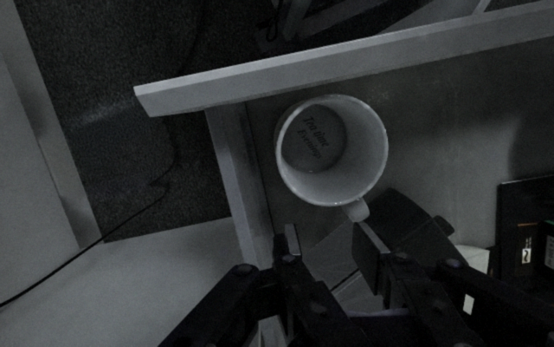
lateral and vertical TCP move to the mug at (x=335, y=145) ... right: 0.04 metres, up: 0.03 metres
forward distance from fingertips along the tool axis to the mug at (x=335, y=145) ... 0.16 metres
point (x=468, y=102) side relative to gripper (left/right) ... right
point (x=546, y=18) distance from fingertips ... 0.20 metres
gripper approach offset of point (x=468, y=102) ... 0.17 metres
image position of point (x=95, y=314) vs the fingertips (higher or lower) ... lower
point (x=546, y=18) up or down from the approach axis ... up
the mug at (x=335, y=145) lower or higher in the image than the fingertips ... higher
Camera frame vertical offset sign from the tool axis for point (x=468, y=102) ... up
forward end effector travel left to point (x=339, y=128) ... 0.16 metres
